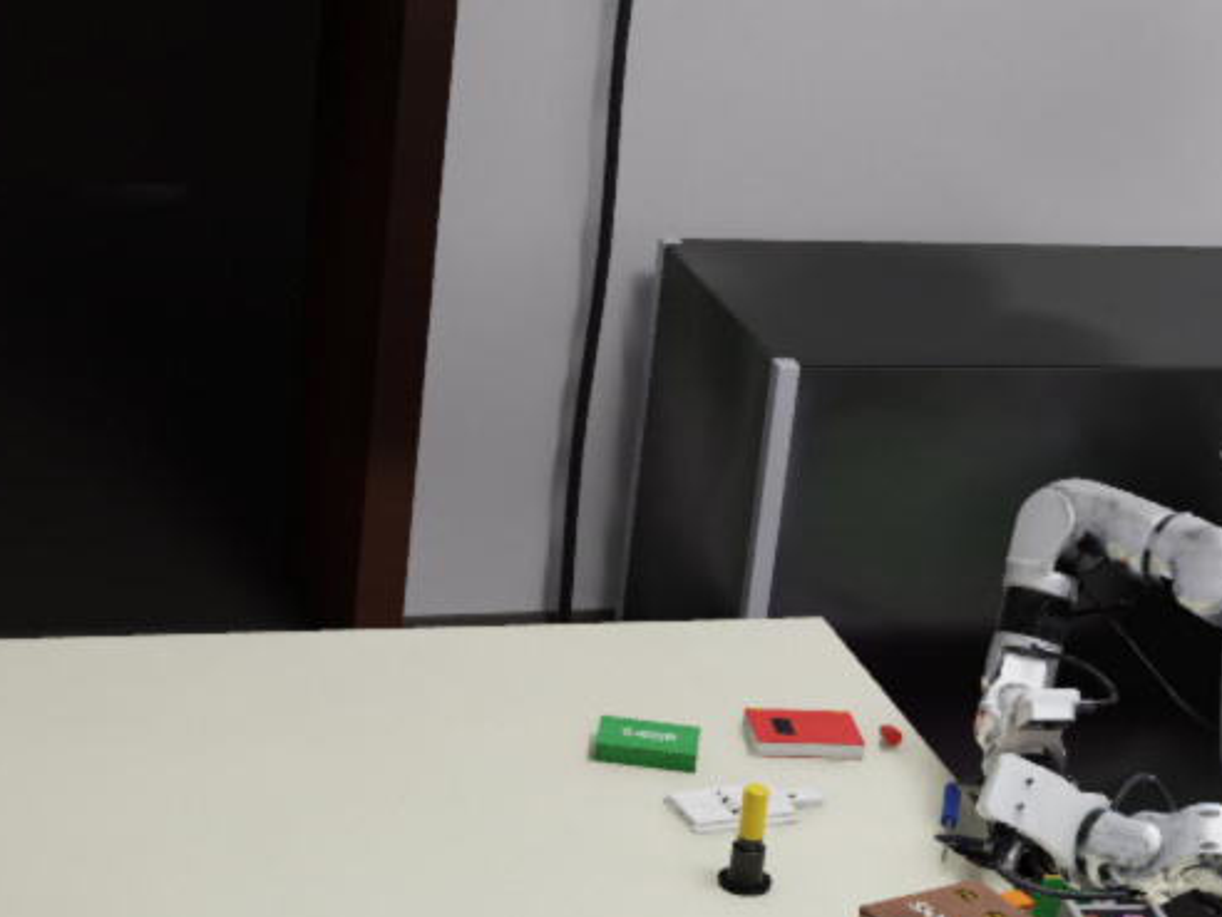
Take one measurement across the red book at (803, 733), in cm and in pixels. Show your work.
Physical size ≈ 10.2 cm
Edge pixels: (745, 732), (861, 735)
Size in pixels = sqrt((861 - 745)^2 + (735 - 732)^2) = 116 px
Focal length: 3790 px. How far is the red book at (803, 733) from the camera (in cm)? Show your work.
Distance = focal length * physical size / size in pixels = 3790 * 10.2 / 116 = 333.3 cm
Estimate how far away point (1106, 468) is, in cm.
480.2
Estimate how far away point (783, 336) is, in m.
4.673
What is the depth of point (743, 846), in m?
3.053
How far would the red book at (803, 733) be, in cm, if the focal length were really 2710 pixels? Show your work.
Distance = focal length * physical size / size in pixels = 2710 * 10.2 / 116 = 238.3 cm
